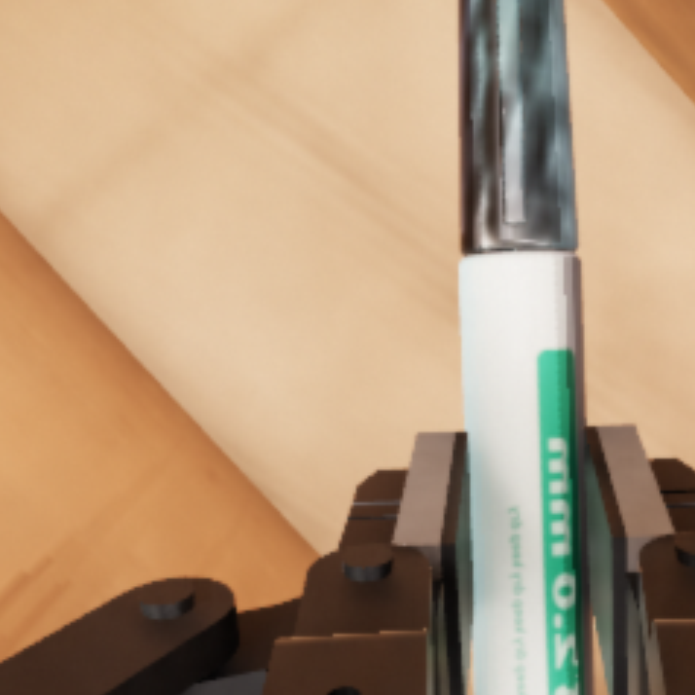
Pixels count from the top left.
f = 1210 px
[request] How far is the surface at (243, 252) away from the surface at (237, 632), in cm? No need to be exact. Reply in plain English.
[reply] The straight-line distance between the surface at (243, 252) and the surface at (237, 632) is 14cm.
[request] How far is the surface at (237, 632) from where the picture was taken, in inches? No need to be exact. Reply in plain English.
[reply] Measured from the camera, the surface at (237, 632) is 5in away.
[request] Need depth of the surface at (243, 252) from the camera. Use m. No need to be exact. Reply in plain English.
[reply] From the viewpoint of this photo, the surface at (243, 252) is 0.25m away.
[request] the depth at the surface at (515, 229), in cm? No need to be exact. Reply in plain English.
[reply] The surface at (515, 229) appears at a camera distance of 15cm.
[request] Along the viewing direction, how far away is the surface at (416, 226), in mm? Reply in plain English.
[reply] The distance from the camera to the surface at (416, 226) is 245mm.
